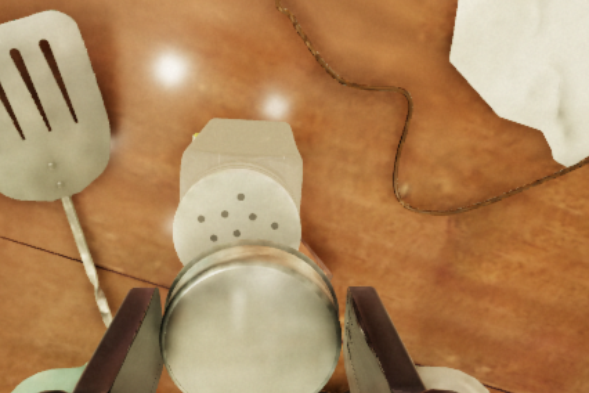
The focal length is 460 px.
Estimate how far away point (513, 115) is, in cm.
21.8
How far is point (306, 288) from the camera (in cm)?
10.3
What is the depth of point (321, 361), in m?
0.108
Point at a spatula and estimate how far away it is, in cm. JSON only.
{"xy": [61, 173], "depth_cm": 23.2}
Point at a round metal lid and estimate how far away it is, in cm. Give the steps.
Position in the image: (270, 336)
Edge pixels: (163, 318), (339, 318)
Size in pixels = 339 - 163 = 176 px
Real size ≈ 4.0 cm
Depth = focal length × real size / size in pixels = 460 × 4.0 / 176 = 10.5 cm
